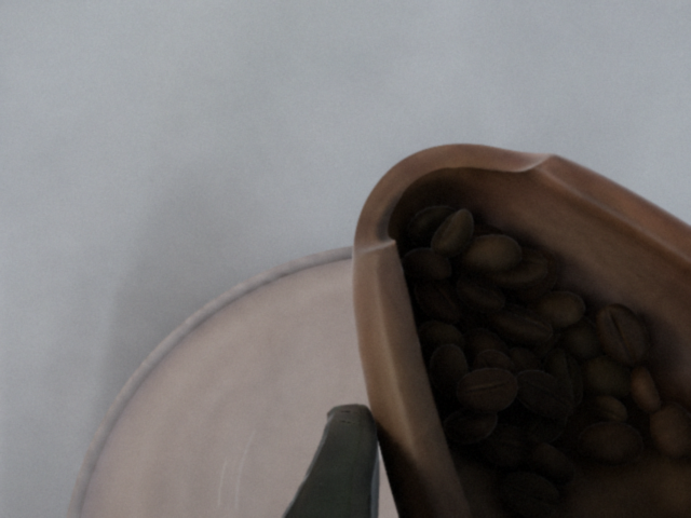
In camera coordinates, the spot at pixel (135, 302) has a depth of 23 centimeters.
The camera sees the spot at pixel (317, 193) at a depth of 23 centimeters.
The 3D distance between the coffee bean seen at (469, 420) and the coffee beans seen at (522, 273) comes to 3 centimeters.
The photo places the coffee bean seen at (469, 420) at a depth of 12 centimeters.
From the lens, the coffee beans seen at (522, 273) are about 13 centimeters away.
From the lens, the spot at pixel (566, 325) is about 13 centimeters away.
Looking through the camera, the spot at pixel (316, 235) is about 23 centimeters away.
